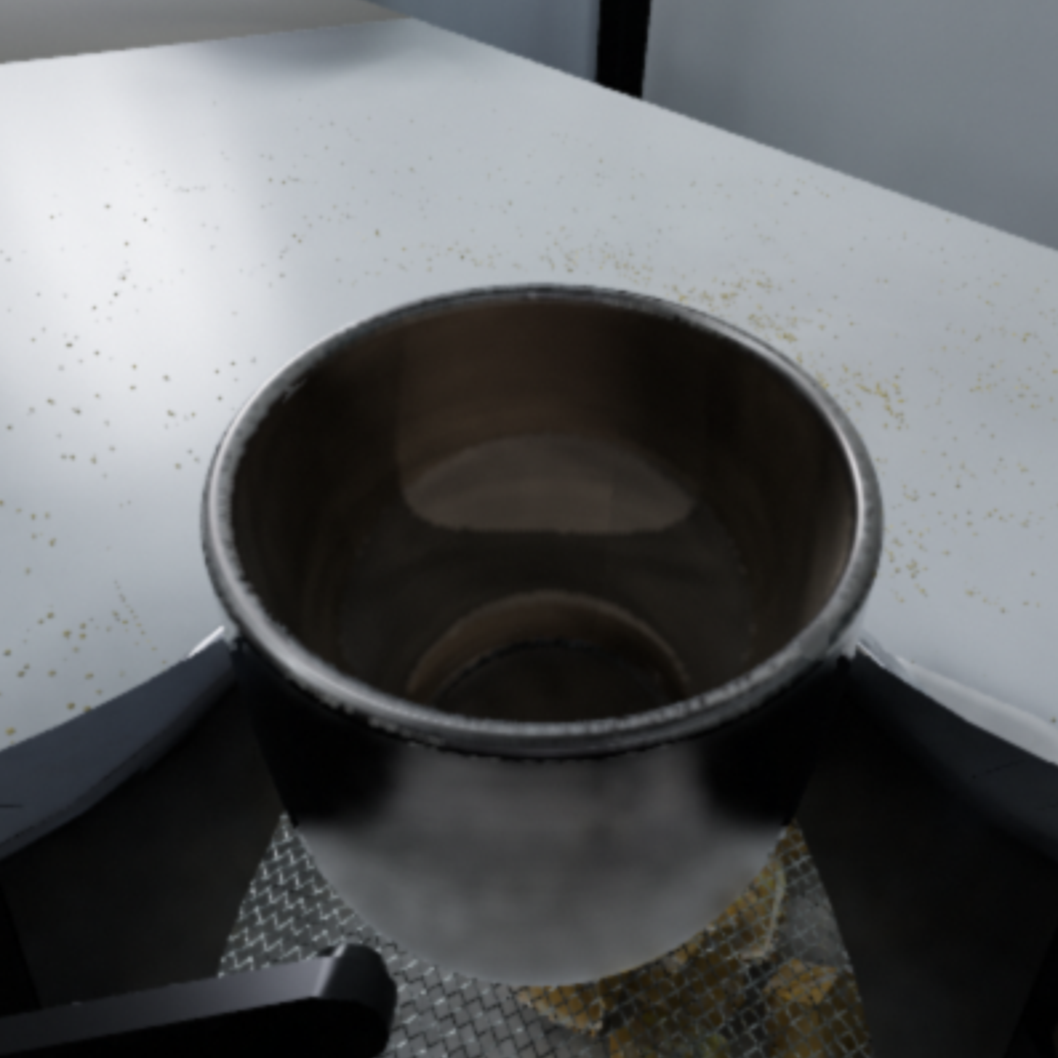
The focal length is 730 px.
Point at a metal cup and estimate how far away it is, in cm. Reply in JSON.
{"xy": [515, 614], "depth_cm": 14.1}
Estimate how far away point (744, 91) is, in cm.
106.5
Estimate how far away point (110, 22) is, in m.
0.80
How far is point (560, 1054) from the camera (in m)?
0.16
